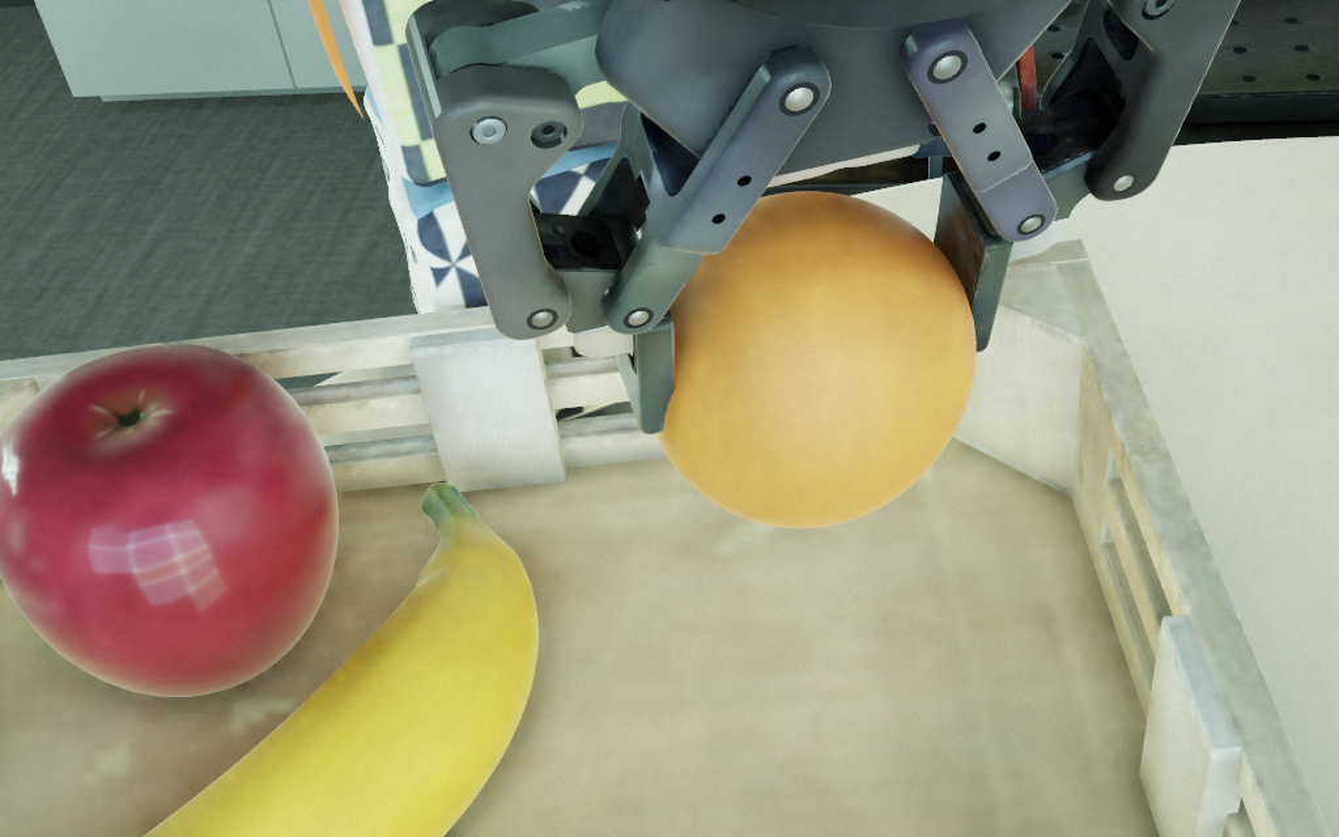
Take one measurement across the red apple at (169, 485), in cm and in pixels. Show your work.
Actual size ≈ 7.9 cm
Edge pixels: (169, 344), (169, 697)
Size in pixels = 697 - 344 = 353 px
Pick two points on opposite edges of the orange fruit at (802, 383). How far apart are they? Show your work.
Actual size ≈ 7.0 cm
Edge pixels: (720, 507), (910, 223)
Size in pixels = sqrt((910 - 720)^2 + (507 - 223)^2) = 342 px
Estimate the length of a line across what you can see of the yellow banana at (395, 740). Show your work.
Actual size ≈ 3.9 cm
Edge pixels: (325, 682), (471, 802)
Size in pixels = sqrt((471 - 325)^2 + (802 - 682)^2) = 189 px
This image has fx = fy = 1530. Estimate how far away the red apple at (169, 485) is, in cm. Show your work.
Depth = focal length * actual size / size in pixels = 1530 * 7.9 / 353 = 34.2 cm
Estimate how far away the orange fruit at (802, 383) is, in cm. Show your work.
Depth = focal length * actual size / size in pixels = 1530 * 7.0 / 342 = 31.3 cm
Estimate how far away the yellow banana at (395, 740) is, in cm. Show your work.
Depth = focal length * actual size / size in pixels = 1530 * 3.9 / 189 = 31.6 cm
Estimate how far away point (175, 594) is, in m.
0.32
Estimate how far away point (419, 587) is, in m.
0.34
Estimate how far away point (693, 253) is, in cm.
27.3
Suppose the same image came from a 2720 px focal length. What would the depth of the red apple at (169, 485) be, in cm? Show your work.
Depth = focal length * actual size / size in pixels = 2720 * 7.9 / 353 = 60.9 cm
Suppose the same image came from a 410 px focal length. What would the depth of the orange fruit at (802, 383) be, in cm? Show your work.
Depth = focal length * actual size / size in pixels = 410 * 7.0 / 342 = 8.4 cm
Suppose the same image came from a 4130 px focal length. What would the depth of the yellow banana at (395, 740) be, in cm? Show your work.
Depth = focal length * actual size / size in pixels = 4130 * 3.9 / 189 = 85.2 cm
